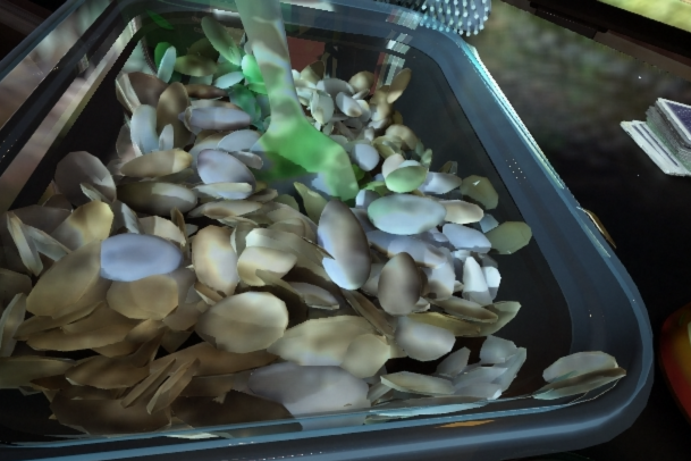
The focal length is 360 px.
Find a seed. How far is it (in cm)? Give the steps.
Position in the image: (394, 219)
Opposite edges: (367, 214), (446, 214)
Apparent span = 446 - 367 = 79 px
Actual span: about 2.4 cm
Depth = focal length * actual span / apparent span = 360 * 2.4 / 79 = 10.9 cm
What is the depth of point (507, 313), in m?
0.085
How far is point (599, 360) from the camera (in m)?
0.069
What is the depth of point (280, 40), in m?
0.136
